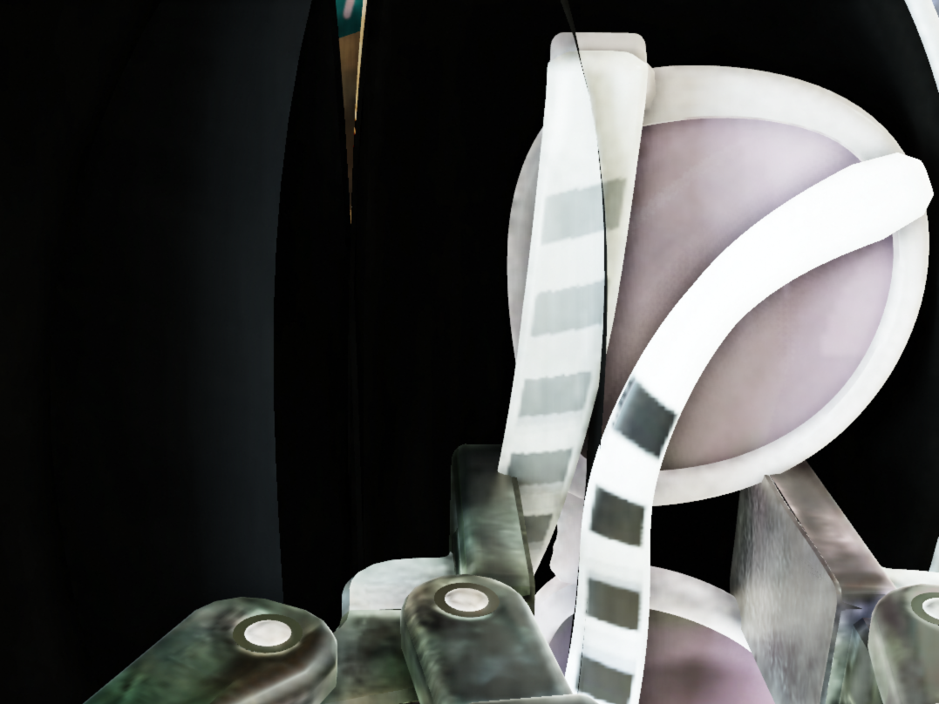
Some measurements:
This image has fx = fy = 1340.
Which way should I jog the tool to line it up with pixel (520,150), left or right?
left
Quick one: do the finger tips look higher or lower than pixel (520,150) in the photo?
lower
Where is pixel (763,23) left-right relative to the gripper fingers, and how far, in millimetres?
14 mm right
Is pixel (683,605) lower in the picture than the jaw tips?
yes
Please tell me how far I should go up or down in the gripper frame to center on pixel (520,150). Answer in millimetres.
44 mm up
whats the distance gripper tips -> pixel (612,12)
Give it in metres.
0.062 m
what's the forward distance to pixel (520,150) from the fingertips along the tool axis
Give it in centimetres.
1.4 cm
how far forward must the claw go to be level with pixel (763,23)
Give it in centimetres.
0.7 cm
